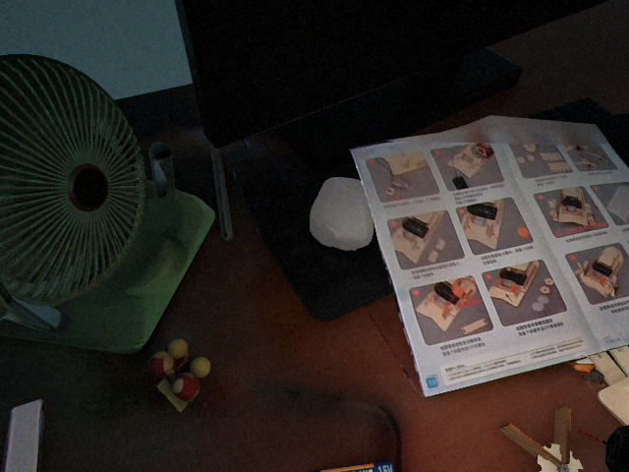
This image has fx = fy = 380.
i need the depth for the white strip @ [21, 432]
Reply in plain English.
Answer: The camera is 247 mm from the white strip @ [21, 432].
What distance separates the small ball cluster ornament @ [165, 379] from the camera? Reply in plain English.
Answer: Looks like 240 mm.
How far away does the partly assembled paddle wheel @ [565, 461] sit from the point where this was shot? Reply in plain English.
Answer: It's 232 mm away.
